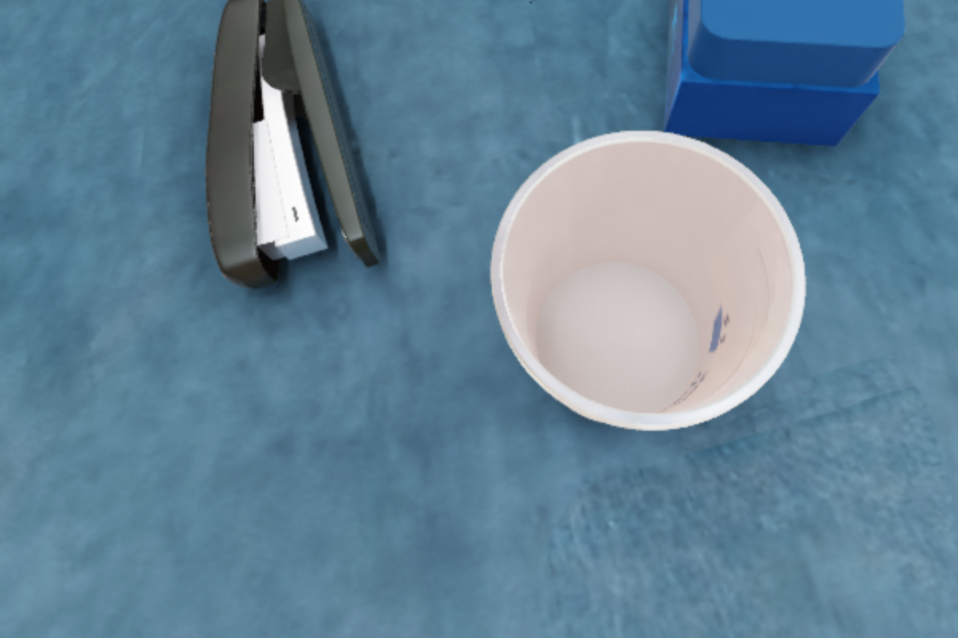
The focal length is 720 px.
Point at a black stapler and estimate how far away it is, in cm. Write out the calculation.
Position in the image: (249, 212)
Opposite edges: (206, 157), (343, 119)
Span in pixels = sqrt((343 - 206)^2 + (157 - 119)^2) = 142 px
Actual span: about 5.2 cm
Depth = focal length * actual span / span in pixels = 720 * 5.2 / 142 = 26.4 cm
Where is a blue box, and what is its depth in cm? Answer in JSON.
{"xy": [810, 59], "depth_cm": 22.9}
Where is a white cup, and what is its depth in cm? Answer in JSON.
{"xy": [653, 292], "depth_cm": 25.0}
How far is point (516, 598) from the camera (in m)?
0.230
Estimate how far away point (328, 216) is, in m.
0.278
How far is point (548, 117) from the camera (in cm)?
28.7
